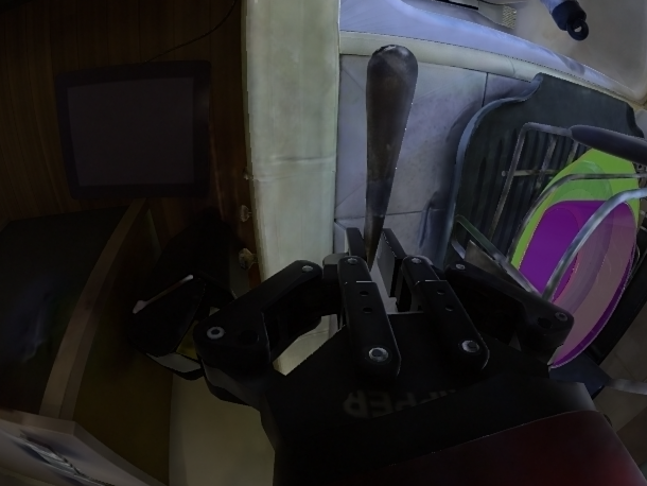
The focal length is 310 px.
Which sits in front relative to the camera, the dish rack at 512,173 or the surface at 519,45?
The dish rack at 512,173.
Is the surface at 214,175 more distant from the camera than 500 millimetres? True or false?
True.
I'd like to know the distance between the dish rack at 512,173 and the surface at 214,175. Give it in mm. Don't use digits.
One thousand ninety millimetres.
